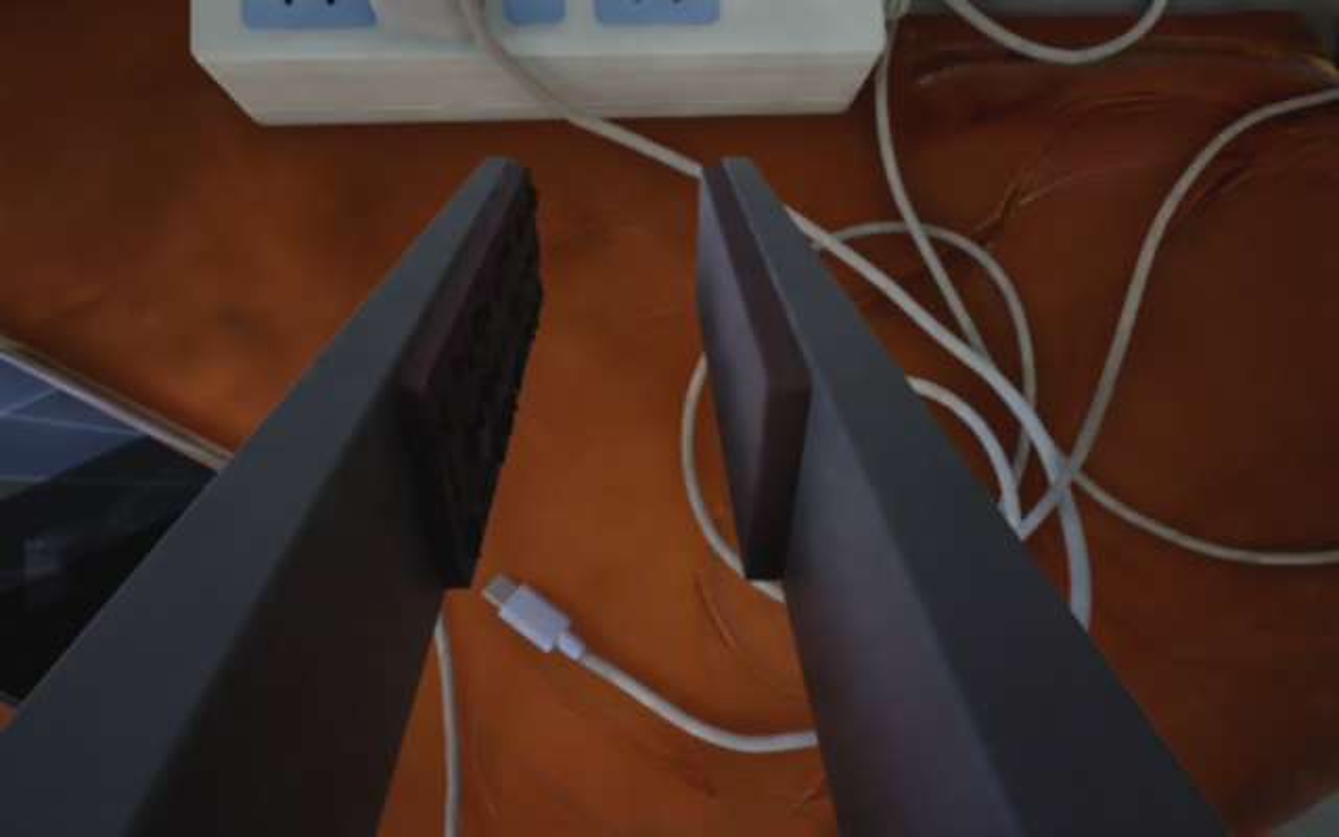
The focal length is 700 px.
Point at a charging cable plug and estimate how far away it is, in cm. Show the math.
Location: (547, 622)
Endpoints: (491, 583), (581, 653)
Span in the image = √((581 − 491)² + (653 − 583)²) = 114 px
Actual span ≈ 3.1 cm
Depth = focal length × actual span ÷ span in the image = 700 × 3.1 ÷ 114 = 19.0 cm
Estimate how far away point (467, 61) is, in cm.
18.3
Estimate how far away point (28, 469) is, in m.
0.179
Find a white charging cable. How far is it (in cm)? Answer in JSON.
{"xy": [1116, 360], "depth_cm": 18.8}
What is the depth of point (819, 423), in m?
0.044
